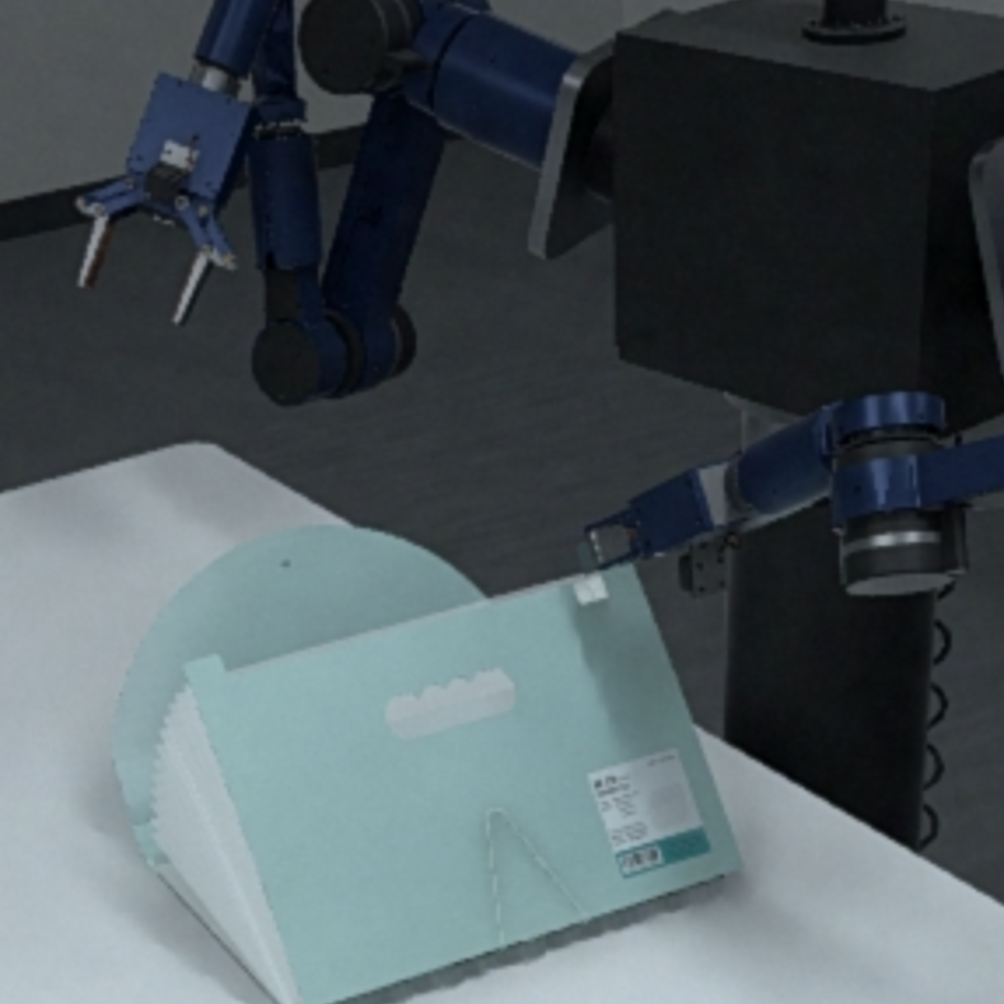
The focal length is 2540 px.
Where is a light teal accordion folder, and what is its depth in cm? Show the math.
Pixel: (439, 788)
Edge pixels: (133, 826), (664, 649)
Apparent span = sqrt((664 - 133)^2 + (826 - 649)^2) = 560 px
Actual span ≈ 40.4 cm
Distance from the camera = focal length * actual span / apparent span = 2540 * 40.4 / 560 = 183.2 cm
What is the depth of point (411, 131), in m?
2.100
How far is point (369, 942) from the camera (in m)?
1.645
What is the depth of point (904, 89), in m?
1.620
